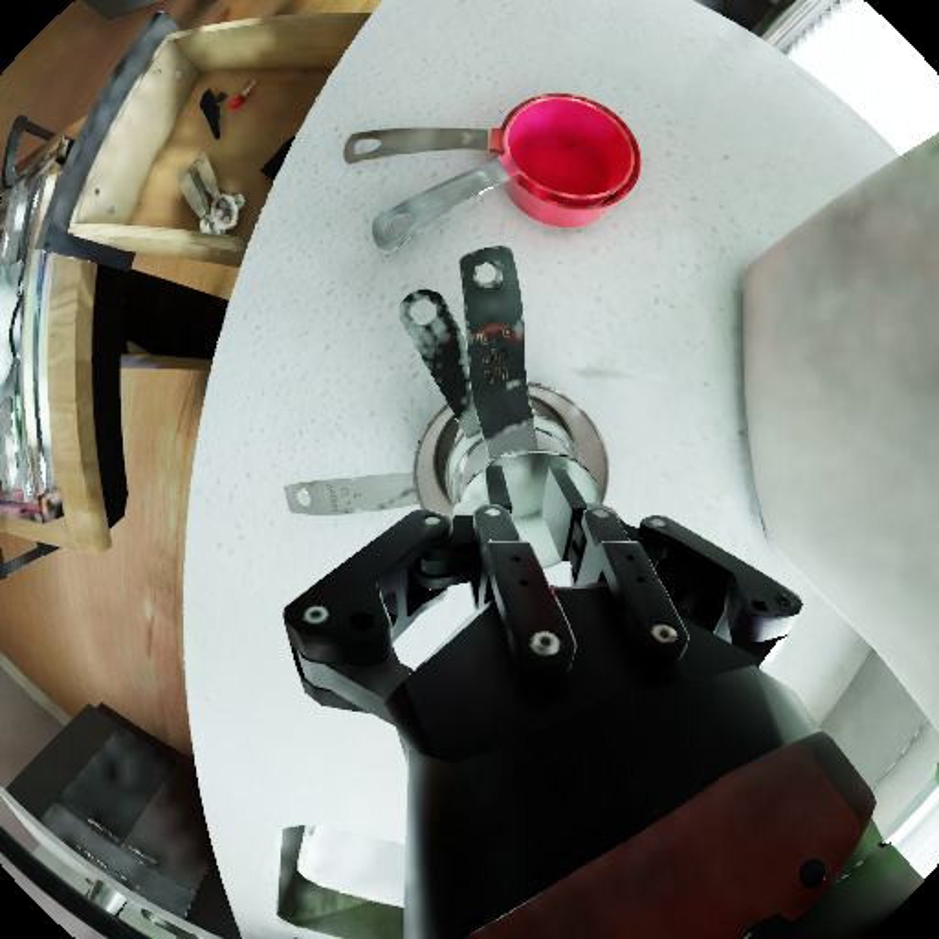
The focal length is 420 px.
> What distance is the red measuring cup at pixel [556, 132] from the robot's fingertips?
Roughly 0.200 m
